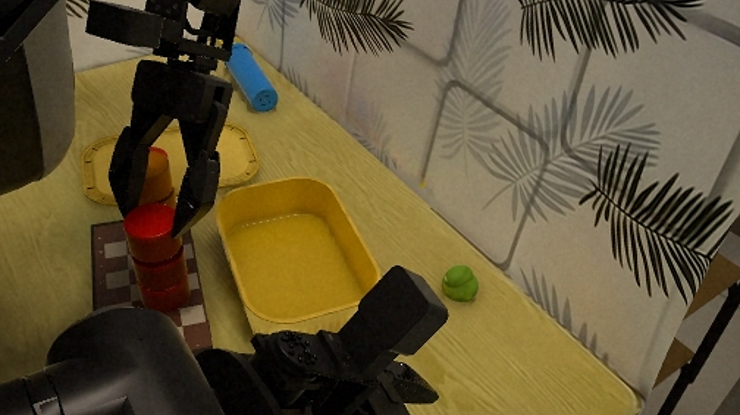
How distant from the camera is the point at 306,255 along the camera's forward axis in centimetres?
88.4

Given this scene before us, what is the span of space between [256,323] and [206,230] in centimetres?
21.2

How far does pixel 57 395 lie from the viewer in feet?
1.098

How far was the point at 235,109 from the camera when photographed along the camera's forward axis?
114.4 cm

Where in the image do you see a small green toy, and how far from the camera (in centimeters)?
[463,277], 83.0 centimeters

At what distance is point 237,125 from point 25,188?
325 mm

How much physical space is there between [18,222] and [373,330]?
0.649 metres

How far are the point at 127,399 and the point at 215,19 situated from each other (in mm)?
452

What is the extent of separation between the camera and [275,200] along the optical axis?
0.919 m

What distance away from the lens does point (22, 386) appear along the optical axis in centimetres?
33.9

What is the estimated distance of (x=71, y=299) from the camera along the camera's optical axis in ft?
2.641

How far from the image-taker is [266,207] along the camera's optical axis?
36.24 inches

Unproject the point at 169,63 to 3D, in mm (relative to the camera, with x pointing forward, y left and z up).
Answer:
(655, 196, 141)

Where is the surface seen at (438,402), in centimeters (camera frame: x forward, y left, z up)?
(73.0, -7.4, -21.3)

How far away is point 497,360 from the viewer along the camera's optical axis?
2.554 ft

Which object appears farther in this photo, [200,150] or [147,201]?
[147,201]

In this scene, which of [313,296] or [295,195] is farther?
[295,195]

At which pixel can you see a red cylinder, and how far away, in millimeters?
(151,226), 684 millimeters

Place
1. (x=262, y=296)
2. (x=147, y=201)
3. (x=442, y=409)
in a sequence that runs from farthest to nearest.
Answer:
(x=262, y=296)
(x=147, y=201)
(x=442, y=409)
